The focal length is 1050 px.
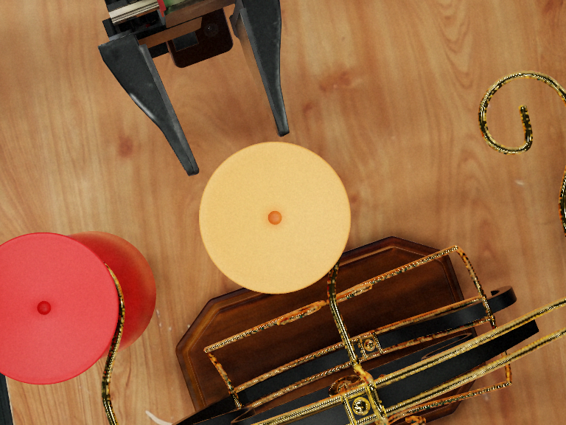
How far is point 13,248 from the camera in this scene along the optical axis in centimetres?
52.4

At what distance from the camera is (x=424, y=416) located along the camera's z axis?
78.5cm

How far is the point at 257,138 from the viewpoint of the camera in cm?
79.9

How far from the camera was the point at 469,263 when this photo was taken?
2.285ft

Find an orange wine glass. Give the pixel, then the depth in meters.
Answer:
[282, 240], 0.526 meters

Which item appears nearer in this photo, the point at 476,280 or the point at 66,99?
the point at 476,280

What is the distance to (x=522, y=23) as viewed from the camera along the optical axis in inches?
32.24

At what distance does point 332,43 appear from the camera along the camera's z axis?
0.807 m

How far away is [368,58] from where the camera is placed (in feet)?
2.654

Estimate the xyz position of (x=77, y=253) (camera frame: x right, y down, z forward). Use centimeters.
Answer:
(-10.3, 2.0, 52.5)

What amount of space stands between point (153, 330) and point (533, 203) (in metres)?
0.306

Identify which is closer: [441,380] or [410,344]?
[441,380]

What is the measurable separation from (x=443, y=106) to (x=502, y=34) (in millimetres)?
74

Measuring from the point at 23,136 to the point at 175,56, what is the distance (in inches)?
6.79

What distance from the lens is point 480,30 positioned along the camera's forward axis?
81.6cm

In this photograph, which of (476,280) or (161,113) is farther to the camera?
(476,280)

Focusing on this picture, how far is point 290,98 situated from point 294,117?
1.5 cm

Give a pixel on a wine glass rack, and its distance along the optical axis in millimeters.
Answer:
(343, 350), 763 millimeters

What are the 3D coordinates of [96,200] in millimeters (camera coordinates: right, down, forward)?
(-140, -9, 788)
